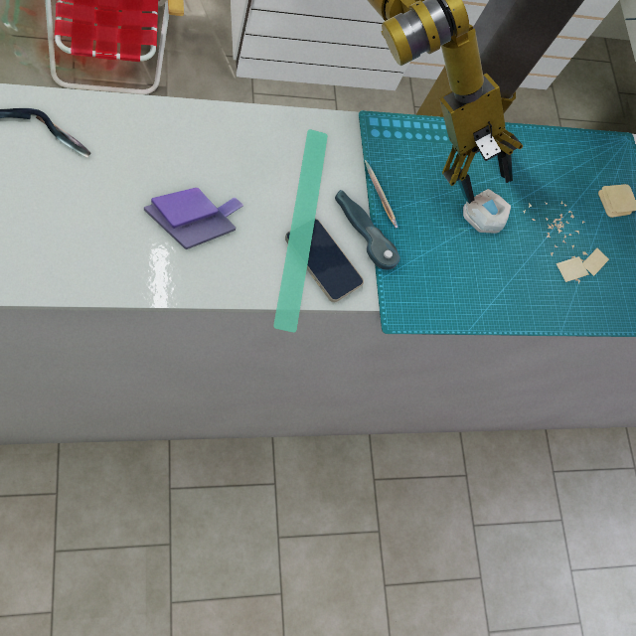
Query: How far does the camera sit from the purple layered slab at [191, 216]?
Result: Approx. 1.27 m
Query: If you stretched a string from the green ruler at [289, 275] straight to the white corner punch at [490, 205], how long would it be?
Result: Approx. 0.41 m
Query: Please report the distance between the lens and the green ruler at [289, 275].
Result: Approx. 1.29 m
Query: depth of the red folding chair at [106, 28]
Result: Approx. 2.39 m
